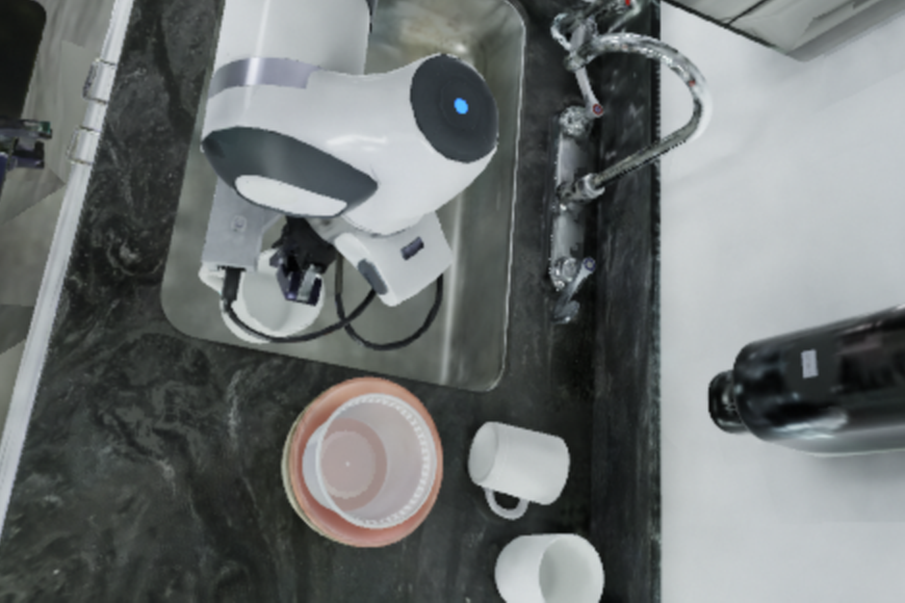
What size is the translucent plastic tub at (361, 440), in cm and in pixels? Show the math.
Real span ≈ 12.1 cm
Opposite edges: (328, 508), (420, 416)
Span in pixels = √((420 − 328)² + (508 − 416)²) = 130 px
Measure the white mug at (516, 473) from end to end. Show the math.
Real span ≈ 10.2 cm
Opposite edges: (468, 462), (563, 484)
Span in pixels = √((563 − 468)² + (484 − 462)²) = 98 px
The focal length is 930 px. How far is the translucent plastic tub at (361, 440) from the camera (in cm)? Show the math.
Depth = focal length × real span / span in pixels = 930 × 12.1 / 130 = 86.6 cm
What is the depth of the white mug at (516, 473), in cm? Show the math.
Depth = focal length × real span / span in pixels = 930 × 10.2 / 98 = 96.8 cm
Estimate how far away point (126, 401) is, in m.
0.85
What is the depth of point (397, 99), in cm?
55.1
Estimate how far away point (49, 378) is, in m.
0.83
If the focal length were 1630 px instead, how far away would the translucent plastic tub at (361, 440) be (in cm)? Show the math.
Depth = focal length × real span / span in pixels = 1630 × 12.1 / 130 = 151.7 cm
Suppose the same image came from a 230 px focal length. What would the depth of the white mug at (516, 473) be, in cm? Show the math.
Depth = focal length × real span / span in pixels = 230 × 10.2 / 98 = 23.9 cm
